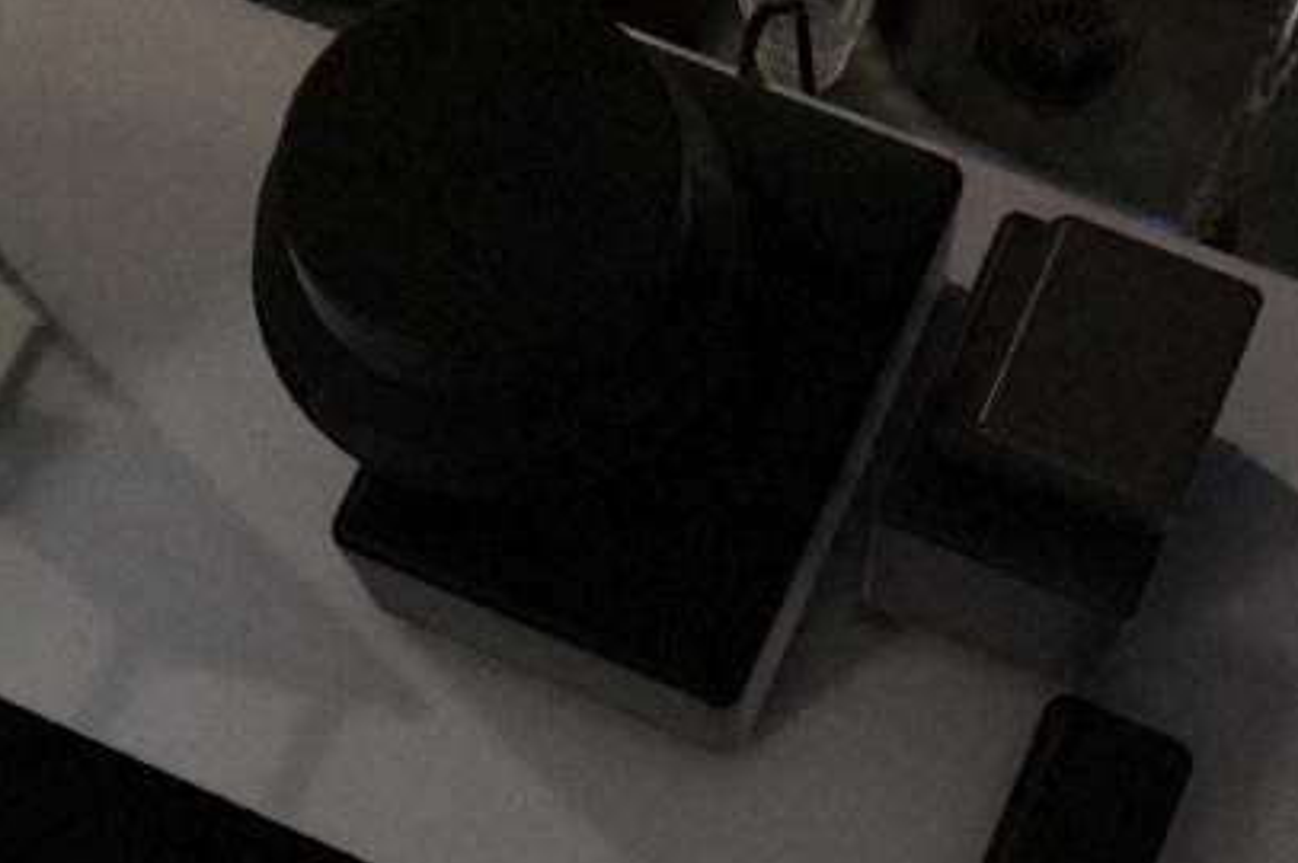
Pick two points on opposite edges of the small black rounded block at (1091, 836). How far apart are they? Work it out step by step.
Physical size ≈ 6.0 cm
Endpoints: (1004, 802), (1156, 862)
Apparent size = sqrt((1156 - 1004)^2 + (862 - 802)^2) = 163 px
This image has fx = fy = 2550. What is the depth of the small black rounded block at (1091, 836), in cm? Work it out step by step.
Distance from the camera = focal length * physical size / apparent size = 2550 * 6.0 / 163 = 93.9 cm
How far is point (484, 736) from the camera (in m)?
1.034
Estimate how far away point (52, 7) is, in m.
1.149
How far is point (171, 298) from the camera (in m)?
1.102
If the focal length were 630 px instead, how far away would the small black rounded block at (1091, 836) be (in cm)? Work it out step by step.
Distance from the camera = focal length * physical size / apparent size = 630 * 6.0 / 163 = 23.2 cm
